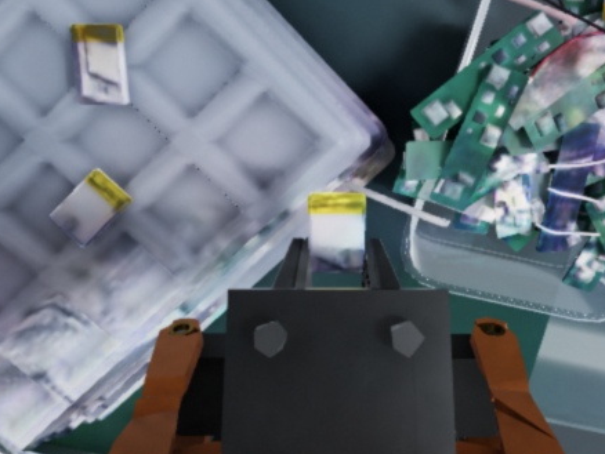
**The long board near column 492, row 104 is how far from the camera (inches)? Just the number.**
7.4

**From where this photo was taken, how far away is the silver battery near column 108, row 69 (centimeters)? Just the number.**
19.5

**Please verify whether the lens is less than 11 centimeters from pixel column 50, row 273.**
no

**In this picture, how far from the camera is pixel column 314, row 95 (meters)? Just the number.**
0.205

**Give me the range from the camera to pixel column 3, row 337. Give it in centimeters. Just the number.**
25.1

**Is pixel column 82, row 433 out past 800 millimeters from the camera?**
yes

